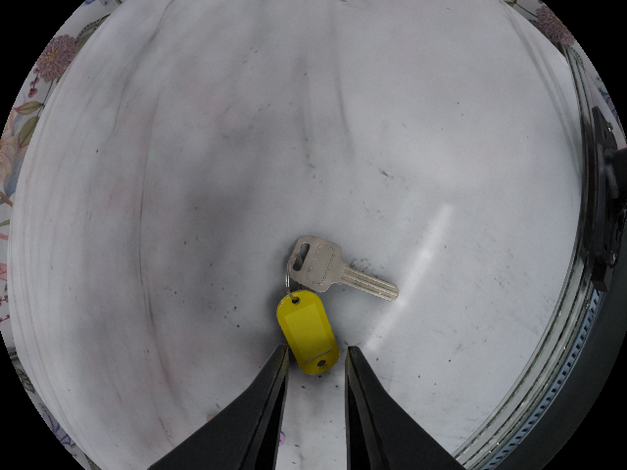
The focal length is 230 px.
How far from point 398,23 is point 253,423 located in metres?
0.24

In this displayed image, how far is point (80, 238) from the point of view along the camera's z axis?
11.6 centimetres

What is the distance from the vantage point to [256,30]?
4.44 inches

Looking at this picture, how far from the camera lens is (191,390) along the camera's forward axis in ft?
0.36

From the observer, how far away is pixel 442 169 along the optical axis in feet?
0.35

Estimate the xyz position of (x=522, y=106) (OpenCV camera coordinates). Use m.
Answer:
(0.171, -0.105, 0.105)

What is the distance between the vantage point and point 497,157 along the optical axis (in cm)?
10.6

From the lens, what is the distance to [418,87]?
108 mm

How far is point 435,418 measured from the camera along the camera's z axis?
0.341 ft

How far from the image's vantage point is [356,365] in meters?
0.07

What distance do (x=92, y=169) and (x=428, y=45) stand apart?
28.0 centimetres

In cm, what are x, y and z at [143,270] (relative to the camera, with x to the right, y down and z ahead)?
(-10.6, 2.2, 11.2)

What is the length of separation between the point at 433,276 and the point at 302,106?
0.381ft

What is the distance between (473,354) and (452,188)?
0.346 ft
